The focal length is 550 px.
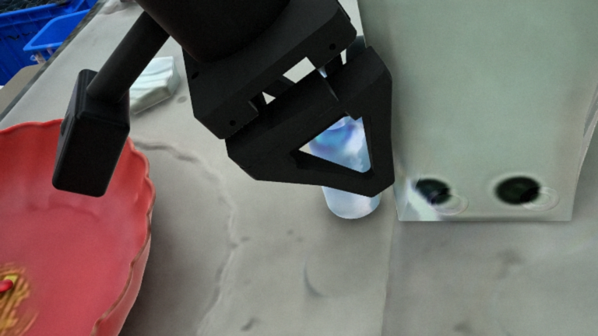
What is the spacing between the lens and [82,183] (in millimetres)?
235

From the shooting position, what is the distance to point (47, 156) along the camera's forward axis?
0.388 m

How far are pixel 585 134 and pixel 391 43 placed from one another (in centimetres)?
9.6

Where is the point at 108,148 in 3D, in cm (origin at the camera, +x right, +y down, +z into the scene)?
(-7.9, -0.8, 22.8)

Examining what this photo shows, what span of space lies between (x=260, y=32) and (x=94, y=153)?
8.7 cm

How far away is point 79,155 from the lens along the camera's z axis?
226 millimetres

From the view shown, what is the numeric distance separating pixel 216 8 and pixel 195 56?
0.098 feet

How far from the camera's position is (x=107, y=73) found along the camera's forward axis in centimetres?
22.4

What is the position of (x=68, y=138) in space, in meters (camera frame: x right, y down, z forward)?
(-0.094, -0.012, 0.222)

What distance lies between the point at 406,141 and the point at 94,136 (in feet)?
0.464

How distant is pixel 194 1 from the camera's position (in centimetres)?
19.2

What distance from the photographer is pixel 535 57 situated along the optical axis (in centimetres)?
21.8

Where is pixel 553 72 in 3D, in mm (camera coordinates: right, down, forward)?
(103, -39, 221)

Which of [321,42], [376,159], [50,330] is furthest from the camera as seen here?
[50,330]

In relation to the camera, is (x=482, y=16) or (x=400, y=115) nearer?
(x=482, y=16)

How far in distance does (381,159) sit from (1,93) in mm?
1043

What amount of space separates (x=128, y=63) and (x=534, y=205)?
206 mm

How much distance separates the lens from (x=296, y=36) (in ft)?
0.619

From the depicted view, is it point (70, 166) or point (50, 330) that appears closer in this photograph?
point (70, 166)

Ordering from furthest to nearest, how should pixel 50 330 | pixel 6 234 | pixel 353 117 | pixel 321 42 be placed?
pixel 6 234 > pixel 50 330 > pixel 353 117 > pixel 321 42

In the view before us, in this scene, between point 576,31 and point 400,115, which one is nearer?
point 576,31

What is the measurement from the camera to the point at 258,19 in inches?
7.92

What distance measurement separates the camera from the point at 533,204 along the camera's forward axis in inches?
10.87
